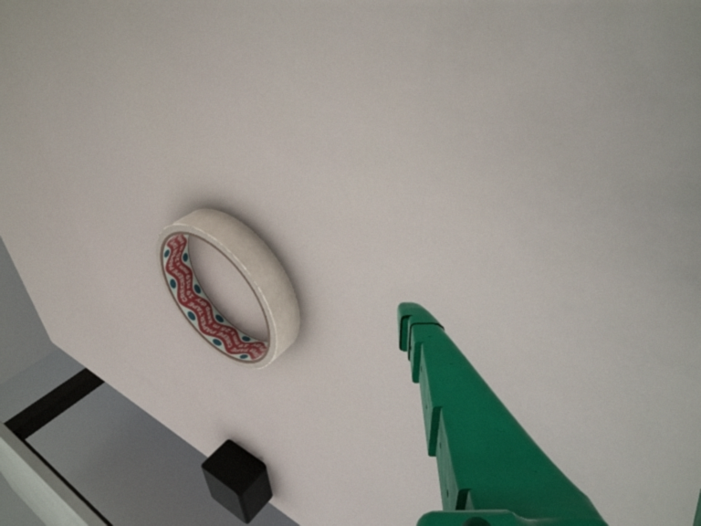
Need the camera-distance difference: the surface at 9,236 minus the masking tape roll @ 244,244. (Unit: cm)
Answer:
24.6 centimeters
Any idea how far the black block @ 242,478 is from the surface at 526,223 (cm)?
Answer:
31.1 centimeters
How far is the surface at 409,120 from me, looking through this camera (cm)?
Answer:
18.0 centimeters
